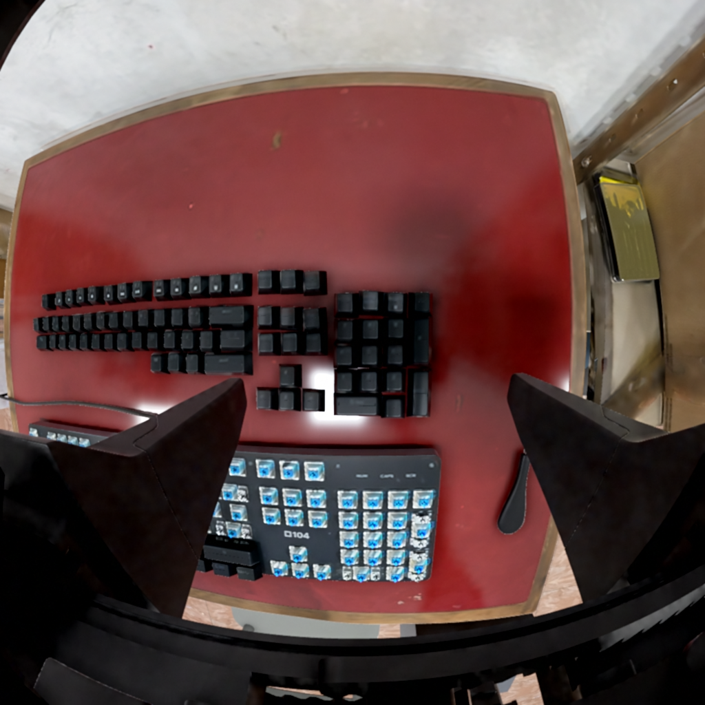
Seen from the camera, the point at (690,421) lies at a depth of 23.8 cm.
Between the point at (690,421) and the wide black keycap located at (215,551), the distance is 46.9 cm.
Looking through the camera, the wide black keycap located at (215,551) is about 25.5 cm away.
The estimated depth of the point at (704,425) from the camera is 3.7 cm.
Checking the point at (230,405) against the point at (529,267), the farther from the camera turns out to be the point at (529,267).
